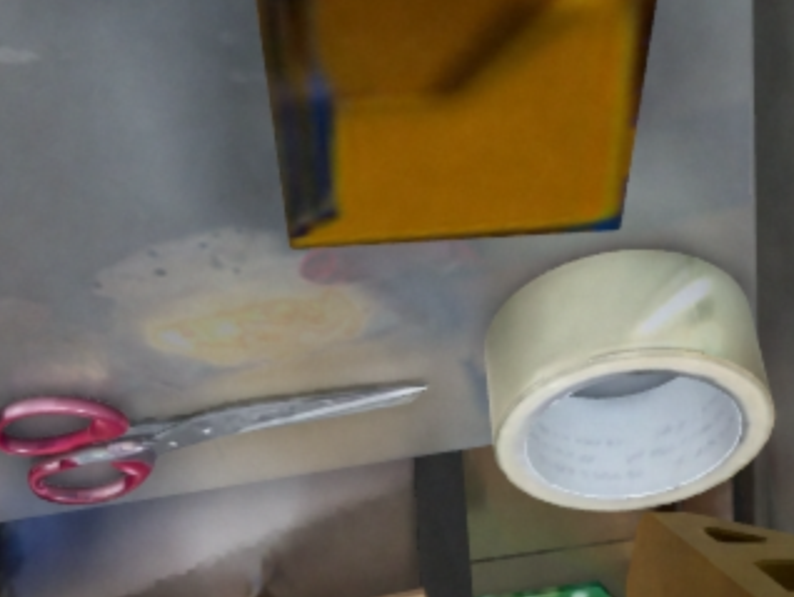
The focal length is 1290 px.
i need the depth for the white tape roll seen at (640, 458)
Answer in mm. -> Depth: 499mm.
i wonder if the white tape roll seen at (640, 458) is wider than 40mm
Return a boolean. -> true
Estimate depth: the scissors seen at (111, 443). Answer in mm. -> Around 545mm.
